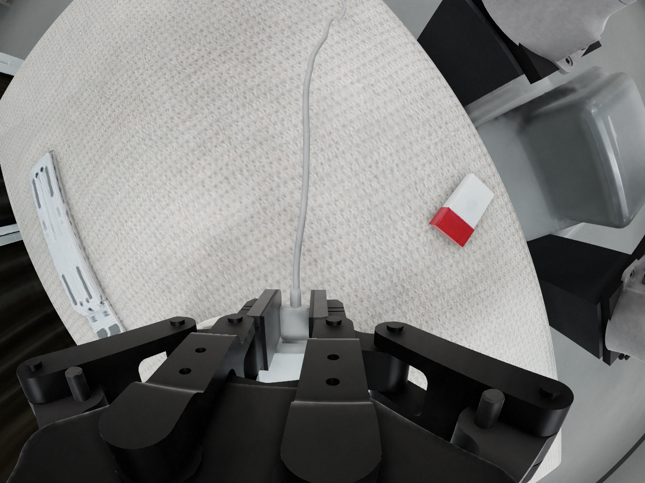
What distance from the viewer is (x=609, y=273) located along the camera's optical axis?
0.31 meters

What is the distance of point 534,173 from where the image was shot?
400 mm

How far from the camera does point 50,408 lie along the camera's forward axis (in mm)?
35

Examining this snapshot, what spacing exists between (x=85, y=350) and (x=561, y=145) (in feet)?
1.72

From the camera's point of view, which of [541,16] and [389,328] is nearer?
[389,328]

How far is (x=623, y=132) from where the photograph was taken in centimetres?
21.3

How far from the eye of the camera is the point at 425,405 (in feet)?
0.20

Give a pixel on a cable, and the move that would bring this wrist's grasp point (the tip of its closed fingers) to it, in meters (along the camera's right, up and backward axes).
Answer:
[320, 42], offset (0.011, 0.142, -0.006)

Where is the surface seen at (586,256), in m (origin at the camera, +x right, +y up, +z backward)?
(0.514, -0.030, -0.383)

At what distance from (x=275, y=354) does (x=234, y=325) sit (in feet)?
0.14

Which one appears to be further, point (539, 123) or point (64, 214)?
point (539, 123)

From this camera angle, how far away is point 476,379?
4.9cm

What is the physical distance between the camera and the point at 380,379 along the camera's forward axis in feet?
0.25

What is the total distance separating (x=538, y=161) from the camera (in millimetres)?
378

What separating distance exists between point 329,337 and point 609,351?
567mm

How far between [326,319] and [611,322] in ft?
1.65

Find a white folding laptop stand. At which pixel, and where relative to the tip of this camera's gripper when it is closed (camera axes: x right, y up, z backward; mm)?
[59,230], offset (-330, 47, -133)

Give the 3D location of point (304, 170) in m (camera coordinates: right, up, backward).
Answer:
(-0.008, 0.031, -0.123)
